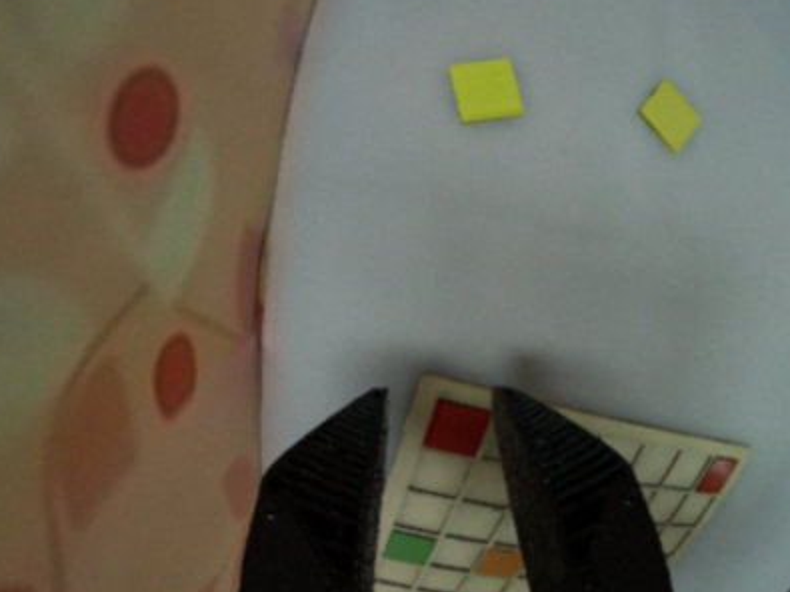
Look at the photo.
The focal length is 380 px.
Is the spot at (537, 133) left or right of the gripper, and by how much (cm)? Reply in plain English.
To line the gripper up with the spot at (537, 133), it needs to move 4.1 centimetres right.
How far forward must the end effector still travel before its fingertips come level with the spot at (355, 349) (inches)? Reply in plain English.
The forward offset of the spot at (355, 349) from the gripper's fingertips along the gripper's pointing direction is 1.6 inches.
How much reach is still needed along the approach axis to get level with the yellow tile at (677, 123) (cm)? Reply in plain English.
The fingertips would come level with the yellow tile at (677, 123) after a forward move of 5.7 centimetres.
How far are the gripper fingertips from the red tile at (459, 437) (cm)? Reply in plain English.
Measured from the fingertips, the red tile at (459, 437) is 5.2 centimetres away.
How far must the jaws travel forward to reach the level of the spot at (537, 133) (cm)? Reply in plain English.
In the gripper's forward direction, the gap from the tips to the spot at (537, 133) measures 6.2 centimetres.
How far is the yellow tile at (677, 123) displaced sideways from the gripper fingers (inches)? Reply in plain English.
Measured left/right from the fingertips, the yellow tile at (677, 123) sits 4.2 inches right.
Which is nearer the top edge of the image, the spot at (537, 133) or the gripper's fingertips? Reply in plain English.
The spot at (537, 133) is closer to the top edge than the gripper's fingertips.
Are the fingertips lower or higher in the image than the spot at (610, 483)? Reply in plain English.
The fingertips are higher in the image.
